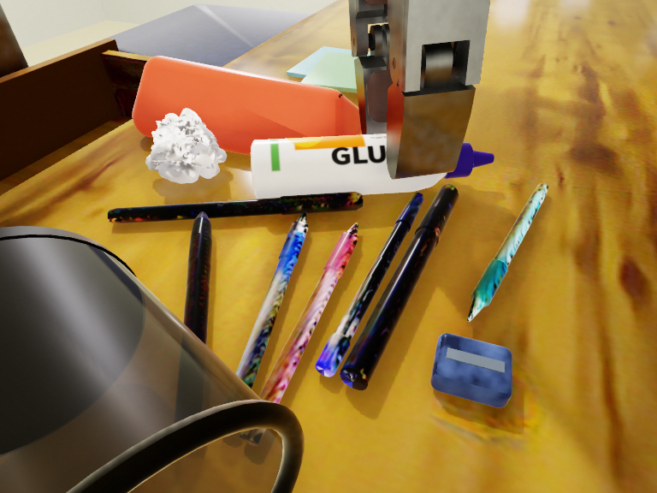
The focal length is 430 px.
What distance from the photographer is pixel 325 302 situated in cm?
20.0

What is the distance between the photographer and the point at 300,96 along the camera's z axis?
0.948 feet

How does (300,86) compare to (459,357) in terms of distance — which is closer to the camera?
(459,357)

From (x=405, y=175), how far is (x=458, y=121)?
0.038m

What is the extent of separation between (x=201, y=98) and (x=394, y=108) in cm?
16.1

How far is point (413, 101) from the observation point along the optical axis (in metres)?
0.191

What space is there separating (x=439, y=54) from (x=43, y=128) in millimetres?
545

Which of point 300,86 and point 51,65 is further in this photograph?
point 51,65

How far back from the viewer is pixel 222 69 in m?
0.306

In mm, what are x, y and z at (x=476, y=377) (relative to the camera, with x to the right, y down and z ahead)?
(57, 50, 163)

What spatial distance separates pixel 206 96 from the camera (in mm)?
303

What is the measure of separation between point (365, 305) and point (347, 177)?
3.44 inches

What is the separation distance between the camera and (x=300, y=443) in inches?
4.39

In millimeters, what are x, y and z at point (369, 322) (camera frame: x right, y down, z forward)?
(17, 32, 183)

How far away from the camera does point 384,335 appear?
0.584 feet

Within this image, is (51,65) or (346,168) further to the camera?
(51,65)

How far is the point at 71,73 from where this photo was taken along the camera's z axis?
557 mm
